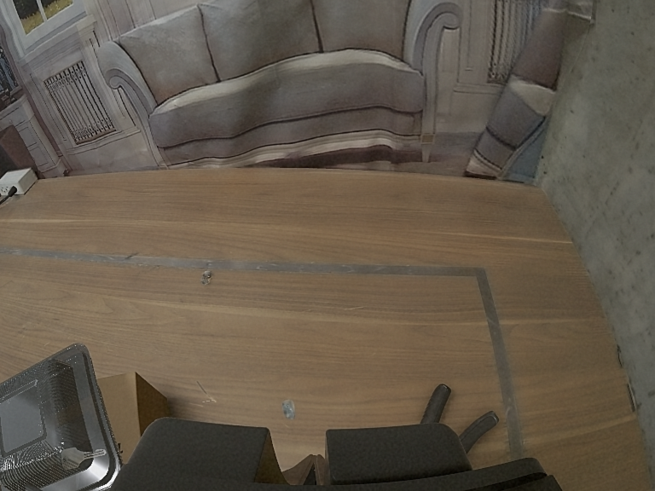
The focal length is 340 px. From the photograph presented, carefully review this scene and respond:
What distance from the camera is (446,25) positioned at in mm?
439

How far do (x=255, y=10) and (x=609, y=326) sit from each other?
2.483 feet

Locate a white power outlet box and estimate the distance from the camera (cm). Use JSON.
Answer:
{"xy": [29, 178], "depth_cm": 67.5}

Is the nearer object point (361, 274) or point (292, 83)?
point (361, 274)

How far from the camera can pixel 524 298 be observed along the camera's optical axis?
17.71 inches

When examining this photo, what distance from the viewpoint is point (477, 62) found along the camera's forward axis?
477 millimetres

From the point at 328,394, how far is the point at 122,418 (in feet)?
0.752

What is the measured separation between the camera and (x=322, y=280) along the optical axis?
0.482m

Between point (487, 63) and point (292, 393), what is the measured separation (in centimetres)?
58.9

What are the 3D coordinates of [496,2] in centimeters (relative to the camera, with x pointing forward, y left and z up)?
(39.4, -27.1, 39.0)

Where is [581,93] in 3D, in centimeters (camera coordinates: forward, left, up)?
(47.9, -49.3, 29.6)

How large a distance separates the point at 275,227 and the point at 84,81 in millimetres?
530

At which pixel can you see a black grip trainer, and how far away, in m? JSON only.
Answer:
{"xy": [472, 430], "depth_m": 0.306}

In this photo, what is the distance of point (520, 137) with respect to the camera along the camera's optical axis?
1.823 ft

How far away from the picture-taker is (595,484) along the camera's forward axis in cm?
24.8

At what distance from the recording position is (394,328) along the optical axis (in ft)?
1.398

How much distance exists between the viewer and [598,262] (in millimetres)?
458

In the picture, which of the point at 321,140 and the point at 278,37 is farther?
the point at 321,140

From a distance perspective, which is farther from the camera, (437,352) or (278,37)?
(278,37)
